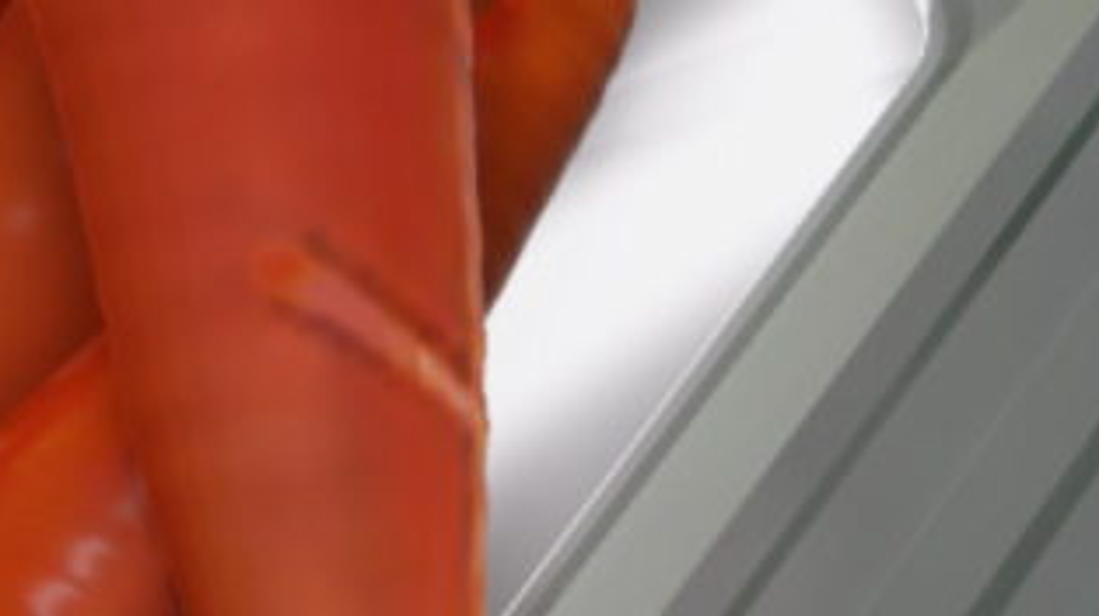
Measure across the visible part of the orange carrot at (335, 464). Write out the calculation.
Real span ≈ 3.0 cm
Edges: (150, 508), (489, 428)
Span in pixels = sqrt((489 - 150)^2 + (508 - 428)^2) = 348 px
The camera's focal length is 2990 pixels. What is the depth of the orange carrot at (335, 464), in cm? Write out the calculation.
Distance from the camera = focal length * real span / span in pixels = 2990 * 3.0 / 348 = 25.8 cm
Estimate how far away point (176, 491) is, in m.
0.253
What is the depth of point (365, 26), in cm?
25.2
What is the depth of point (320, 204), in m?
0.249
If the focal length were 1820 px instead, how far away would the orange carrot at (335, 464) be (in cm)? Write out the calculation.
Distance from the camera = focal length * real span / span in pixels = 1820 * 3.0 / 348 = 15.7 cm
